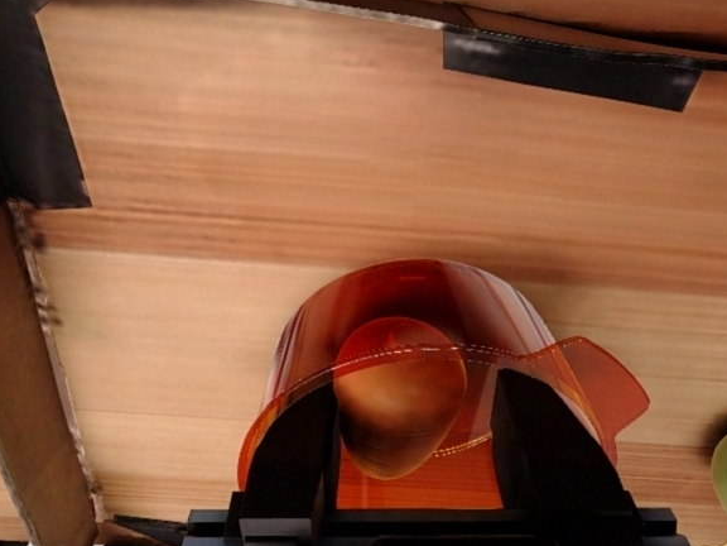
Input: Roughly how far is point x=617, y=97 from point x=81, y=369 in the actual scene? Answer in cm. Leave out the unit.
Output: 15.7
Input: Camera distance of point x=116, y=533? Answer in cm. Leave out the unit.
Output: 20.0
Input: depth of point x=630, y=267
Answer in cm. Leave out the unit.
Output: 13.4
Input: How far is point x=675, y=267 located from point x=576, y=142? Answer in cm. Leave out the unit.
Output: 4.7
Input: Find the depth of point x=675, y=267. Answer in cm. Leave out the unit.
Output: 13.5
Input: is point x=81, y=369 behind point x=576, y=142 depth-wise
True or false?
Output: True.
